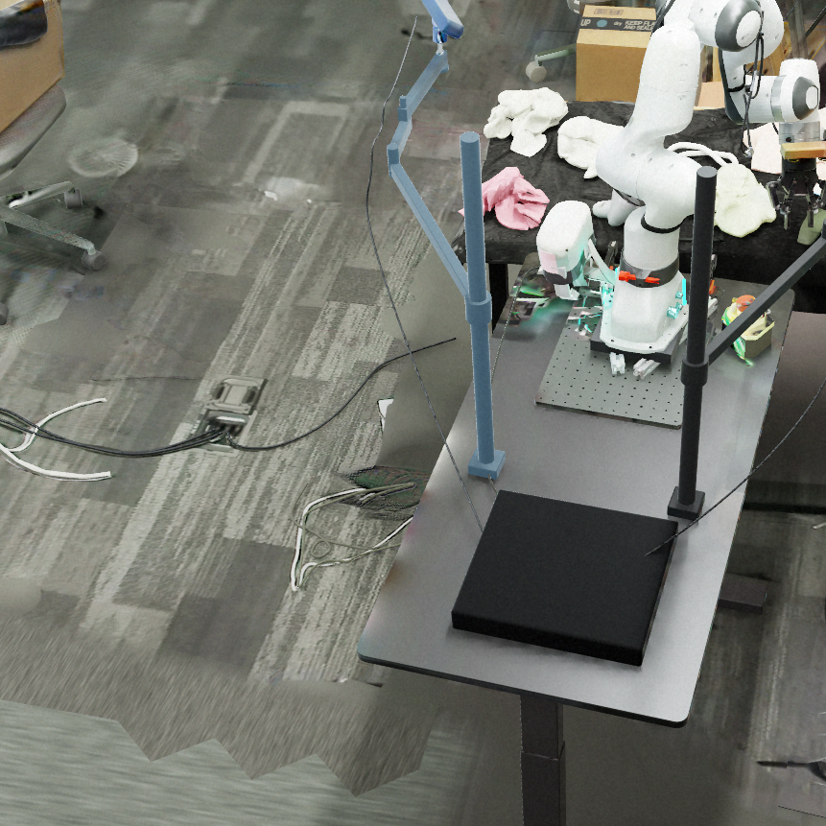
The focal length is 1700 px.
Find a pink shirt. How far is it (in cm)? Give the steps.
Position in the image: (492, 189)
Edge pixels: (501, 223), (523, 178)
Size in the image = √((523 - 501)² + (223 - 178)²) = 50 px
True size ≈ 11.7 cm
Distance = focal length × true size / size in the image = 1700 × 11.7 / 50 = 397.8 cm
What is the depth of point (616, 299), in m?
3.502
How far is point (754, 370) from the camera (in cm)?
352.1
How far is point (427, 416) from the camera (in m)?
4.814
